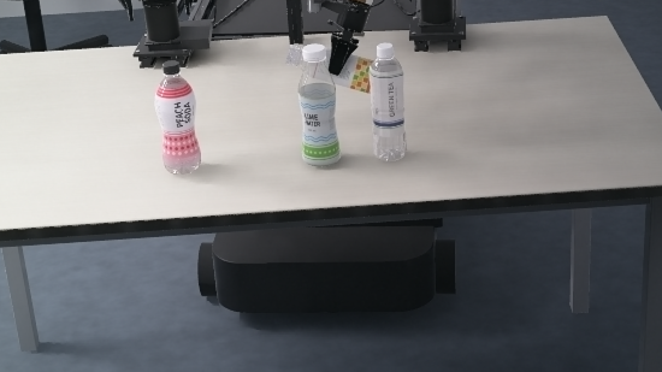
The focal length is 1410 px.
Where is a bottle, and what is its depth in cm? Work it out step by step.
Pixel: (318, 153)
Edges: (315, 60), (322, 166)
Size in pixels = sqrt((322 - 315)^2 + (166 - 60)^2) = 106 px
Actual size ≈ 20.2 cm
Distance from the camera = focal length * actual size / size in pixels = 1410 * 20.2 / 106 = 268.7 cm
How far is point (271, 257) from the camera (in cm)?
342.2
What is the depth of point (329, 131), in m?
2.586
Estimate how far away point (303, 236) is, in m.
3.504
